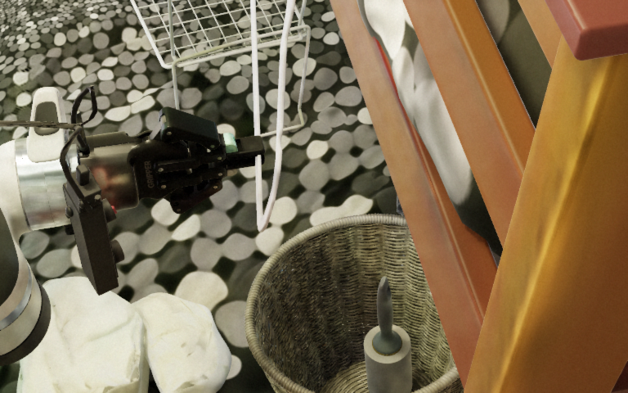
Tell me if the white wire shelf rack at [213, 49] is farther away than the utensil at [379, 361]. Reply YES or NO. YES
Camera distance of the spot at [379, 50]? 81.2 cm
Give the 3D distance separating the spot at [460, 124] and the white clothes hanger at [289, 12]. 38.2 cm
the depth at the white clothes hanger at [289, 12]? 97.2 cm
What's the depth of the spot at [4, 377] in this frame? 144.6 cm
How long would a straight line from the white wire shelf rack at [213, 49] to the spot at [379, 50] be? 80.9 cm
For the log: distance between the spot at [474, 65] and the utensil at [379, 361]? 78.9 cm
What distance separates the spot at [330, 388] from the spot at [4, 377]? 45.9 cm
